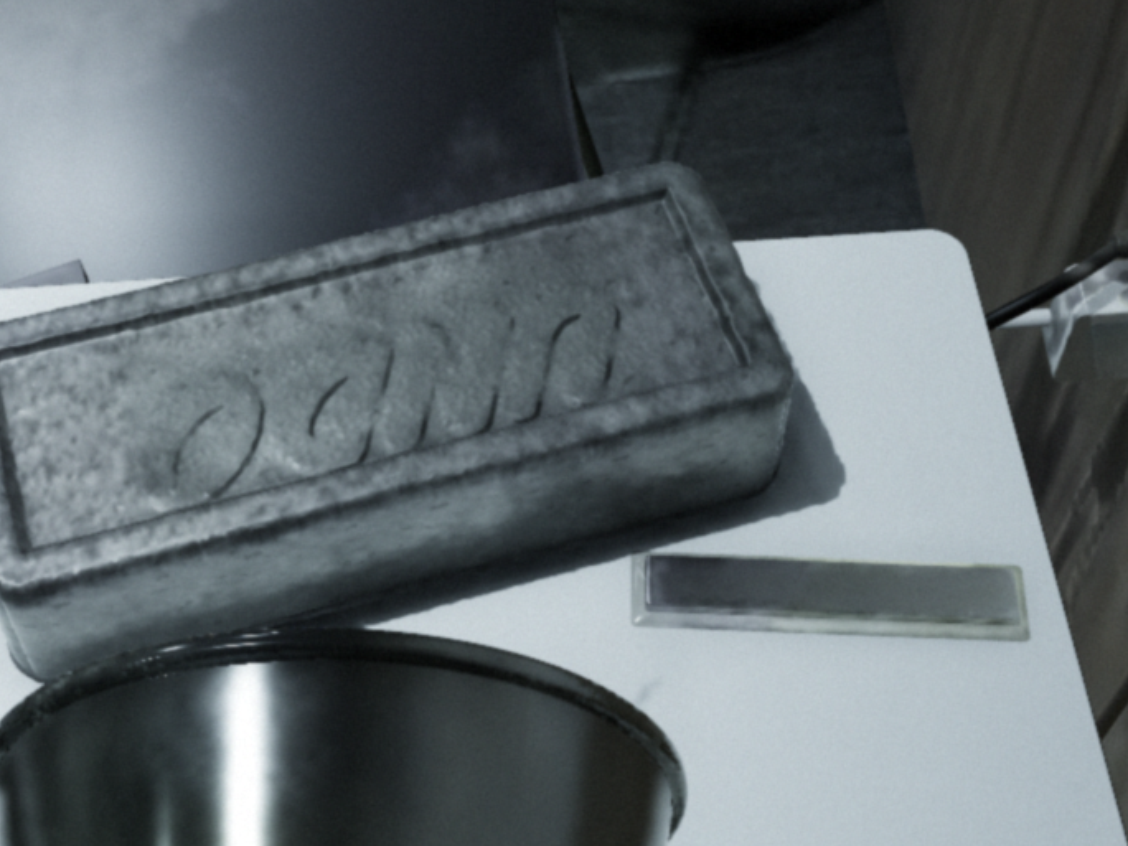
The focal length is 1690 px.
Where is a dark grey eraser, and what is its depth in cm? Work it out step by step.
Location: (141, 484)
Edge pixels: (329, 242), (415, 590)
Span in pixels = sqrt((415 - 329)^2 + (590 - 242)^2) = 358 px
Actual span: about 5.8 cm
Depth = focal length * actual span / span in pixels = 1690 * 5.8 / 358 = 27.4 cm
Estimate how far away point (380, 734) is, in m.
0.144
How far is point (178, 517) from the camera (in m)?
0.249
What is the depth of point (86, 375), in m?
0.263
